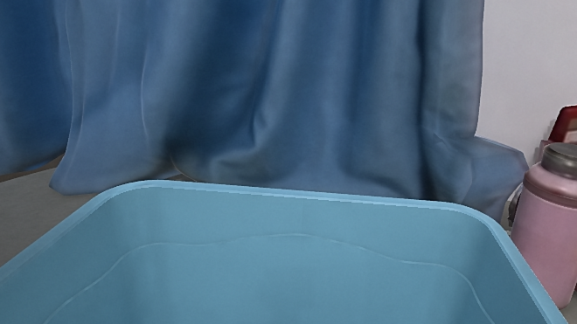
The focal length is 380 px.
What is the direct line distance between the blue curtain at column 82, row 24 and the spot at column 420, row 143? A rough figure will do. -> approximately 0.56 metres
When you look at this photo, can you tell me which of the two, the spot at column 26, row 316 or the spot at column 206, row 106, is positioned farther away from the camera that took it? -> the spot at column 206, row 106
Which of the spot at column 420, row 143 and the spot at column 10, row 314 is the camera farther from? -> the spot at column 420, row 143
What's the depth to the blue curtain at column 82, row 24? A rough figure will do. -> approximately 0.64 metres
